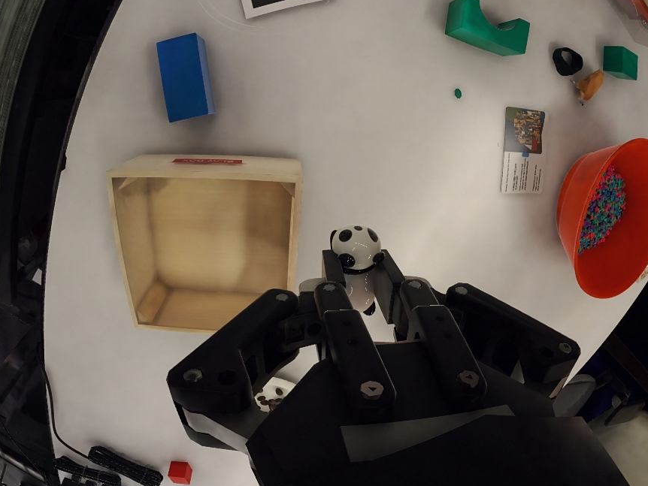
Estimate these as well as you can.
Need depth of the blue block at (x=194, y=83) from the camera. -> 20.2 centimeters
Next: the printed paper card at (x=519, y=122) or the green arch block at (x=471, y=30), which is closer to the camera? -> The green arch block
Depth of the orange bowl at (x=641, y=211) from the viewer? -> 27.4 centimeters
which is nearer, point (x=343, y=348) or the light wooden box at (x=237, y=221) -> Point (x=343, y=348)
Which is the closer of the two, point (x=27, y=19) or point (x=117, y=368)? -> Point (x=27, y=19)
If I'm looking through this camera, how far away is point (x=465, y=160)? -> 27.4 centimeters
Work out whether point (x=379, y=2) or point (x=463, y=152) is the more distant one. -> Point (x=463, y=152)
